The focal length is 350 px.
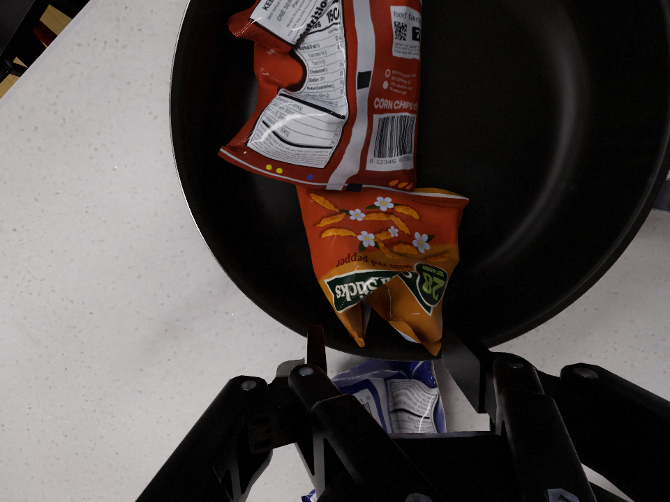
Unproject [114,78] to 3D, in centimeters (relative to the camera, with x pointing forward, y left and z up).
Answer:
(22.7, 15.1, 11.8)

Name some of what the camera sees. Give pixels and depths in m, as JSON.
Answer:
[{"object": "orange snack bag", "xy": [407, 280], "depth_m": 0.202}, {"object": "red snack bag", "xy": [361, 49], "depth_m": 0.182}]

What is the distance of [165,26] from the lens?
22.4cm

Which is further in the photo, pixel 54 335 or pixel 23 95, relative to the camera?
pixel 54 335

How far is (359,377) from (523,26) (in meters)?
0.264

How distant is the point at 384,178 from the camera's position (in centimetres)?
23.5

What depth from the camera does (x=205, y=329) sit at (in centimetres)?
27.3

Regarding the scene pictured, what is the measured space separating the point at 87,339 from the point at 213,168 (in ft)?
0.585

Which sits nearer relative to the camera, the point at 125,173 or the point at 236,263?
the point at 236,263

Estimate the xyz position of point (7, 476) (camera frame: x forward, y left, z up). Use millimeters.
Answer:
(287, 291, -201)

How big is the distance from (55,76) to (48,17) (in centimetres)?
108.8

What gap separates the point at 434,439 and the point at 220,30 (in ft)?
0.743

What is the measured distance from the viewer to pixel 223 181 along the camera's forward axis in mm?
234

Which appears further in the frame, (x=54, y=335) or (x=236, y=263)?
(x=54, y=335)

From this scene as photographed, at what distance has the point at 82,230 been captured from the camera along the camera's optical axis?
0.247 m

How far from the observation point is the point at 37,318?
258mm

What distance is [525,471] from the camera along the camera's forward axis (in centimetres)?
7.2

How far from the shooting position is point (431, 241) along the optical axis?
23.1 cm
